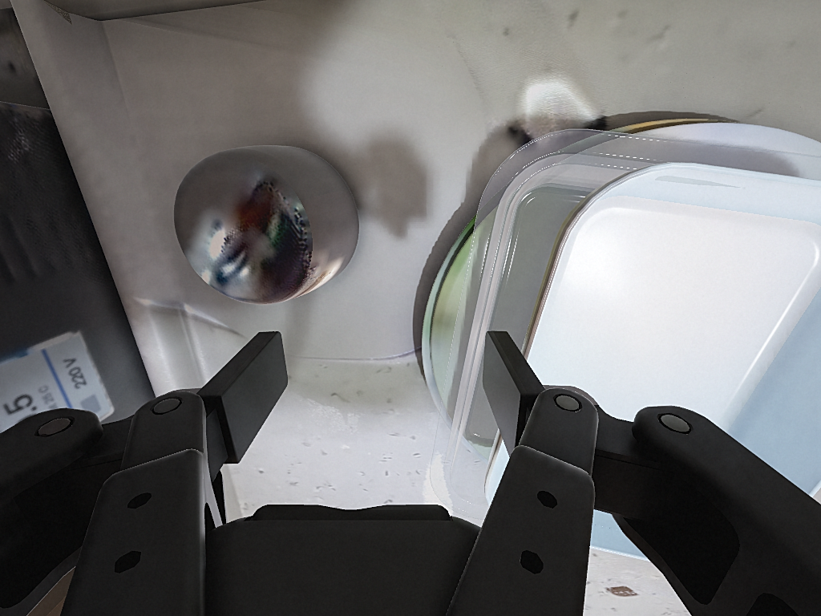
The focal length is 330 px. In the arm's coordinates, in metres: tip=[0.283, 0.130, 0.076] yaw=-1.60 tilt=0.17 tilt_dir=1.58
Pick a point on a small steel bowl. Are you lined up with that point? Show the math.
Small steel bowl: at (230, 203)
Spot straight below the gripper: (424, 270)
Gap right in the image ≈ -0.089 m
Gap up in the image ≈ 0.047 m
Image right, in the arm's axes = (cos(yaw), sin(yaw)) = (cos(-1.60), sin(-1.60)) = (-0.029, -1.000)
Image up, in the arm's axes = (-sin(yaw), cos(yaw)) = (1.000, -0.029)
Move = gap right × image right + gap up × image up = -0.089 × (-0.029, -1.000) + 0.047 × (1.000, -0.029) = (0.050, 0.088) m
Target = tip + move = (0.283, 0.130) + (0.050, 0.088) = (0.333, 0.218) m
Length of the move = √(0.050² + 0.088²) = 0.101 m
Lined up (within 0.02 m)? 0.101 ≥ 0.02, so no
